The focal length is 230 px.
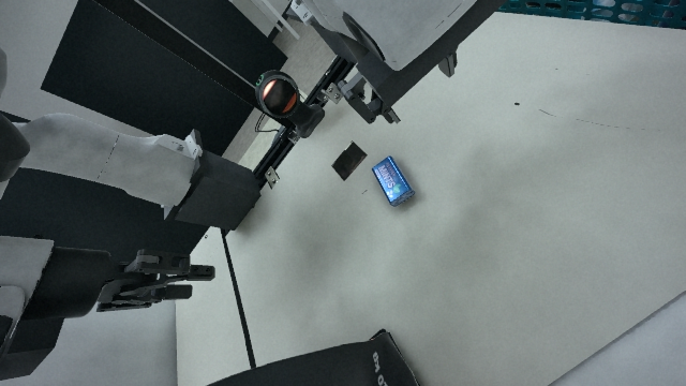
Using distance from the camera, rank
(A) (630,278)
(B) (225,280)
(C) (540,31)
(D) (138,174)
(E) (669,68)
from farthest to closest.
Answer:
(B) (225,280) → (D) (138,174) → (C) (540,31) → (E) (669,68) → (A) (630,278)

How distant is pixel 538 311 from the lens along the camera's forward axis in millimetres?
239

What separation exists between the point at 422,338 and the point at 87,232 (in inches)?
74.62

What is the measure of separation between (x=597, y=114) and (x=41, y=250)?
0.62m

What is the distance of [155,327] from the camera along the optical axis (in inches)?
26.08

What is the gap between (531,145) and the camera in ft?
0.95

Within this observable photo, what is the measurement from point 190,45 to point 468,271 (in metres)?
0.64

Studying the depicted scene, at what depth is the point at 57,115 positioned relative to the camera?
398 mm

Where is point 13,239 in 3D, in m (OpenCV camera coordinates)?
(-0.328, 0.046, 0.226)

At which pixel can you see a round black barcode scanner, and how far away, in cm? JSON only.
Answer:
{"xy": [269, 87], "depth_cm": 48.6}

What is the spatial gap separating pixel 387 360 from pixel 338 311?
0.12 meters

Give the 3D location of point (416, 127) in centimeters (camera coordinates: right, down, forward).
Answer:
(12.9, -11.6, 39.9)

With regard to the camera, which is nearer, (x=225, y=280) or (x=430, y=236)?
(x=430, y=236)

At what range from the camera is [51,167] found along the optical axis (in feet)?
1.31

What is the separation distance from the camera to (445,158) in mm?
351

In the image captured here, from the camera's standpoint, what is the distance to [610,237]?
0.739 ft

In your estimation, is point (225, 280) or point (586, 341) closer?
point (586, 341)

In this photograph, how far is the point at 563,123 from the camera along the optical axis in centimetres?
27.6
